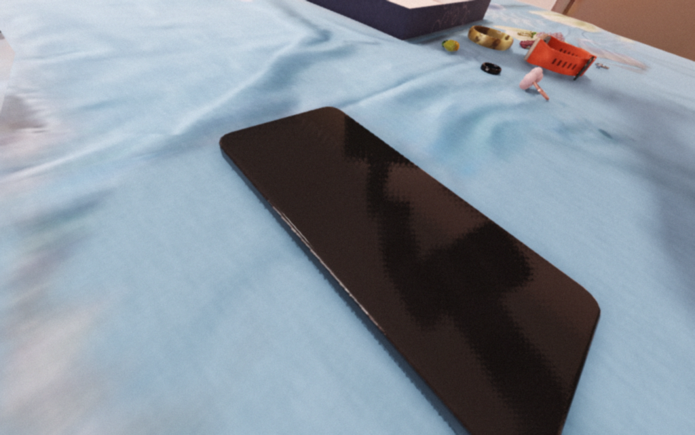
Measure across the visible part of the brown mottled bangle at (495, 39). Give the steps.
True size ≈ 6.0 cm
Edges: (469, 31), (511, 45)
Apparent size = sqrt((511 - 469)^2 + (45 - 31)^2) = 44 px
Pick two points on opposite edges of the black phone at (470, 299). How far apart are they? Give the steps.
True size ≈ 16.0 cm
Edges: (309, 110), (568, 414)
Apparent size = sqrt((568 - 309)^2 + (414 - 110)^2) = 399 px
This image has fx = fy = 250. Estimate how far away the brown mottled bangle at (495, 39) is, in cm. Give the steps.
Depth = focal length * true size / apparent size = 250 * 6.0 / 44 = 34.1 cm
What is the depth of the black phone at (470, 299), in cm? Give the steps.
Depth = focal length * true size / apparent size = 250 * 16.0 / 399 = 10.0 cm
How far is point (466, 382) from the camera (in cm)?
7.1
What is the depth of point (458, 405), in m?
0.067
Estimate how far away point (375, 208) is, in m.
0.107
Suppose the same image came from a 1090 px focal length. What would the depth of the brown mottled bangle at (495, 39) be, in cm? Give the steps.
Depth = focal length * true size / apparent size = 1090 * 6.0 / 44 = 148.6 cm
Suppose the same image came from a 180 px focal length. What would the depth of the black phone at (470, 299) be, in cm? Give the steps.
Depth = focal length * true size / apparent size = 180 * 16.0 / 399 = 7.2 cm
